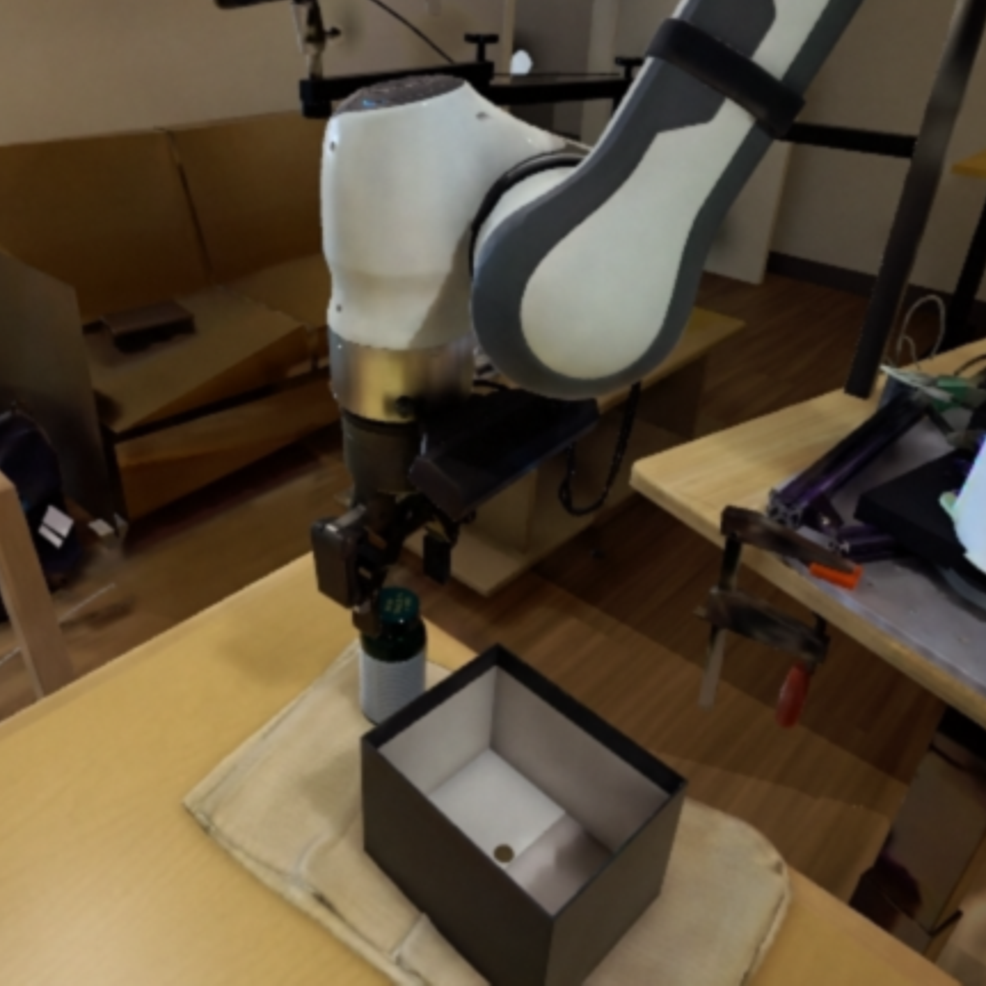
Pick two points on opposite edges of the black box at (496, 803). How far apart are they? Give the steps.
Physical size ≈ 18.6 cm
Opposite edges: (393, 714), (635, 922)
Size in the image = √((635 − 393)² + (922 − 714)²) = 319 px
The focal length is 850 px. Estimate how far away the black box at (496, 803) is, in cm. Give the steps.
Depth = focal length × physical size ÷ size in the image = 850 × 18.6 ÷ 319 = 49.6 cm
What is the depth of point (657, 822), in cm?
46.9
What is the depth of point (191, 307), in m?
2.42
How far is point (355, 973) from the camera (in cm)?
49.7
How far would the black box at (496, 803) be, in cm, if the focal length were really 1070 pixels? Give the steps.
Depth = focal length × physical size ÷ size in the image = 1070 × 18.6 ÷ 319 = 62.4 cm
